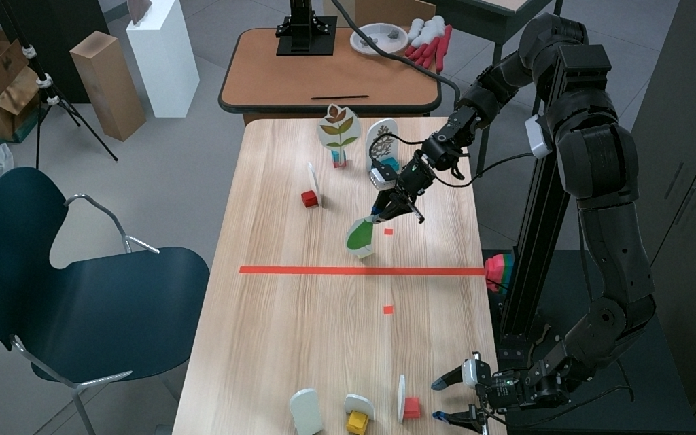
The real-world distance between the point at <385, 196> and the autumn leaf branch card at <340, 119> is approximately 1.0 feet.
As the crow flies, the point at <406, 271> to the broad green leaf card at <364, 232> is 0.4 feet.
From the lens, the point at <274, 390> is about 3.8 feet away.
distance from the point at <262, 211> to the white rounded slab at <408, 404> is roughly 2.0 feet
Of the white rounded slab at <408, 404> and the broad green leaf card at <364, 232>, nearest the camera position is the white rounded slab.
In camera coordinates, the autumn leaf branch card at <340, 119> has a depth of 4.9 feet.
